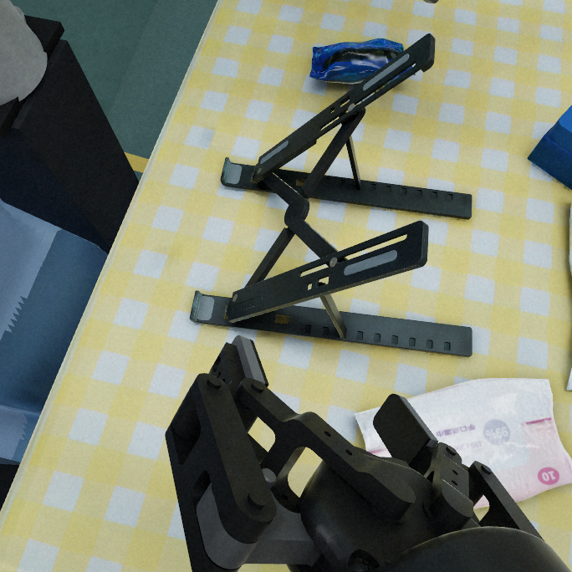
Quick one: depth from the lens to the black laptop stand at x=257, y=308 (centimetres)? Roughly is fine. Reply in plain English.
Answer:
Roughly 40 centimeters from the viewpoint.
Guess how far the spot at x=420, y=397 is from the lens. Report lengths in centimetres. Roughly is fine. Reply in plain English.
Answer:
About 40 centimeters from the camera.
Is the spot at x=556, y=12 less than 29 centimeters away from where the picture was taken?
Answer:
no
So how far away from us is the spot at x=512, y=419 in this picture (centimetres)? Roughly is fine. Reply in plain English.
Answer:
39 centimeters from the camera.
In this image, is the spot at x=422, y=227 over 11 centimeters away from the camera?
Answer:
yes
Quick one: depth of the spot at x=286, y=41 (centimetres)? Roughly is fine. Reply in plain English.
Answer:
Maybe 60 centimeters.
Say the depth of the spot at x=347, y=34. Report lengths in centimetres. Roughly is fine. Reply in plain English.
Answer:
It's 60 centimeters away.
